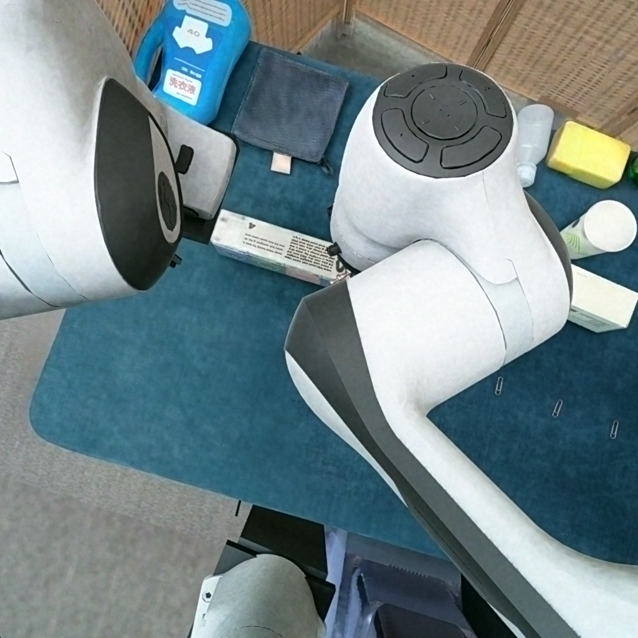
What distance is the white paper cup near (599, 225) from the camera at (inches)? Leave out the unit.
25.4
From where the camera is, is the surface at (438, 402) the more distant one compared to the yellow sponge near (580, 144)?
no
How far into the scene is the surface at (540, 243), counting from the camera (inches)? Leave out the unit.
9.0
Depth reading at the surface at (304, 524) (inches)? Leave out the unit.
30.2
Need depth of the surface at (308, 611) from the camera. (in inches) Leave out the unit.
22.2
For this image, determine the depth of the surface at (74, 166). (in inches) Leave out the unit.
7.5
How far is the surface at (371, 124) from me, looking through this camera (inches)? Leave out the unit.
8.3
